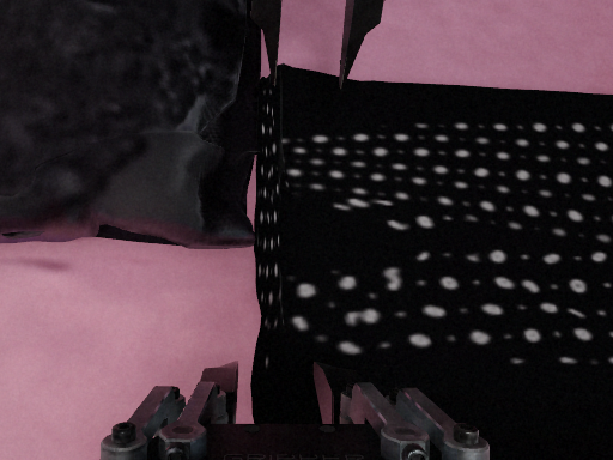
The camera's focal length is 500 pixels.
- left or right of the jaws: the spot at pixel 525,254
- Right
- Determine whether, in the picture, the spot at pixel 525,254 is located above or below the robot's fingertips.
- Above
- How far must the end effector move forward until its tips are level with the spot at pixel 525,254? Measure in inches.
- 1.6 inches
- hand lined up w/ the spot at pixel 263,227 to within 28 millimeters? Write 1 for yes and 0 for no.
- 0
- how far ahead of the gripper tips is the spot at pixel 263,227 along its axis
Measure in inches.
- 1.7 inches
